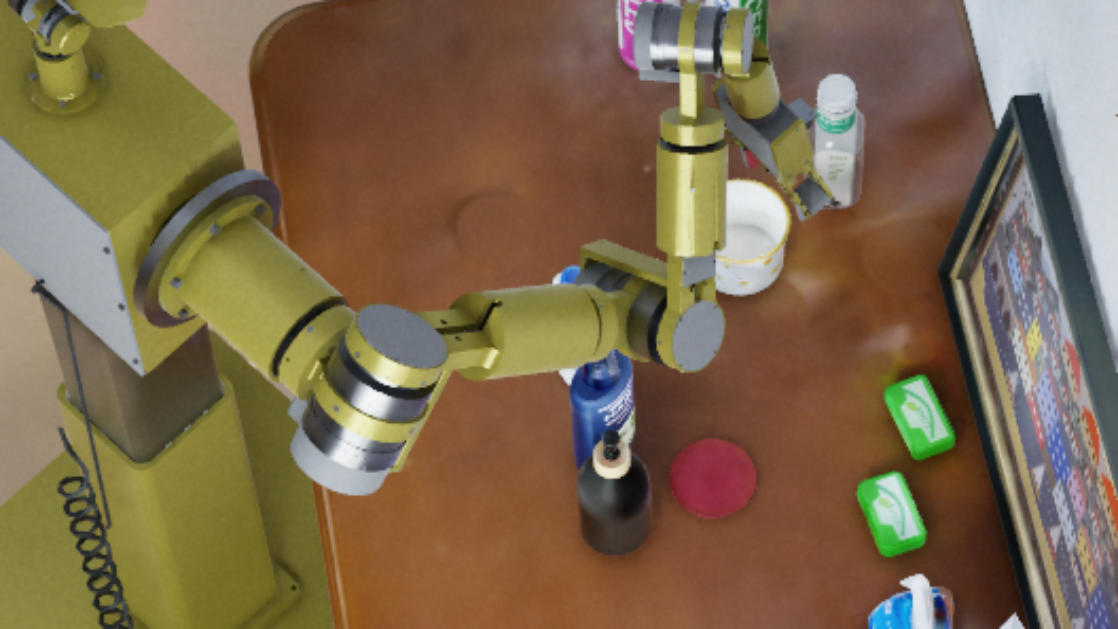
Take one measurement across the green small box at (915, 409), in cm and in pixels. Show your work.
Real size ≈ 8.8 cm
Opposite edges: (901, 381), (937, 452)
Apparent size = √((937 − 901)² + (452 − 381)²) = 80 px
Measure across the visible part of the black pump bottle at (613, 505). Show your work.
Real size ≈ 7.4 cm
Opposite edges: (578, 507), (649, 503)
Apparent size = √((649 − 578)² + (507 − 503)²) = 71 px
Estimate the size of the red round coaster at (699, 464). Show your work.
Real size ≈ 9.1 cm
Opposite edges: (669, 478), (755, 478)
Apparent size = 755 − 669 = 86 px
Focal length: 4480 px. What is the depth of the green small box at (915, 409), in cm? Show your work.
Depth = focal length × real size ÷ apparent size = 4480 × 8.8 ÷ 80 = 492.8 cm
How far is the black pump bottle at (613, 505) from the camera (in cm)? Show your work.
Depth = focal length × real size ÷ apparent size = 4480 × 7.4 ÷ 71 = 466.9 cm
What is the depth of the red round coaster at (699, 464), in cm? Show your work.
Depth = focal length × real size ÷ apparent size = 4480 × 9.1 ÷ 86 = 474.0 cm
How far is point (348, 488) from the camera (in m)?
4.13
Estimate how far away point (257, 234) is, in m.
4.16
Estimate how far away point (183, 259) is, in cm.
414.2
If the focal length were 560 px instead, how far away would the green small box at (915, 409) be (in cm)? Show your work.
Depth = focal length × real size ÷ apparent size = 560 × 8.8 ÷ 80 = 61.6 cm
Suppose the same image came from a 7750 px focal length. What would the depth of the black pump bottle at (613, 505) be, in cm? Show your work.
Depth = focal length × real size ÷ apparent size = 7750 × 7.4 ÷ 71 = 807.7 cm
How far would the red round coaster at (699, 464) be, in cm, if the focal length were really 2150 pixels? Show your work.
Depth = focal length × real size ÷ apparent size = 2150 × 9.1 ÷ 86 = 227.5 cm
